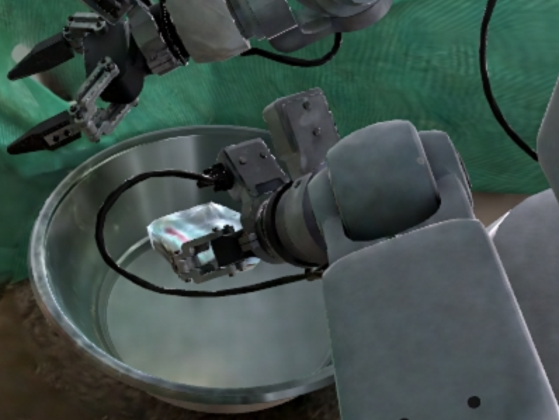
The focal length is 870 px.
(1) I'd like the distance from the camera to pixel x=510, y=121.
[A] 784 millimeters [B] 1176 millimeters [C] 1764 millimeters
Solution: B
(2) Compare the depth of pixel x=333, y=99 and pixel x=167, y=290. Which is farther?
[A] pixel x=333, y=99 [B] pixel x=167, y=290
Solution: A
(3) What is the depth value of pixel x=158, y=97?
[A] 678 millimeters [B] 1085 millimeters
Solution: B
